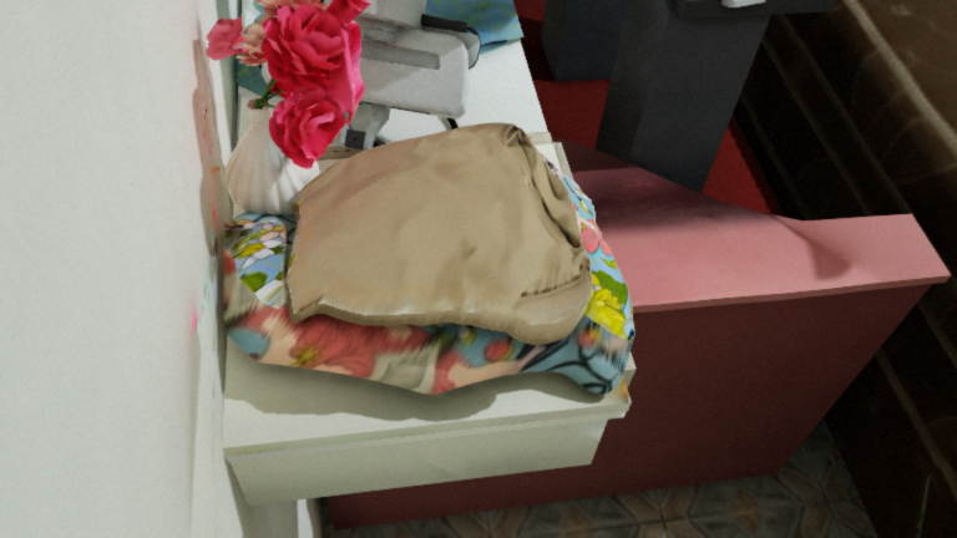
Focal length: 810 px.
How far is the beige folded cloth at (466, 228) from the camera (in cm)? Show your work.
Physical size ≈ 24.5 cm
Opposite edges: (294, 213), (581, 239)
Apparent size = √((581 - 294)² + (239 - 213)²) = 288 px
Depth = focal length × physical size / apparent size = 810 × 24.5 / 288 = 68.9 cm
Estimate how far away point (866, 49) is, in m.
1.323
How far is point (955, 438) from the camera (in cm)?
116.9
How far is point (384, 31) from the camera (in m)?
0.760
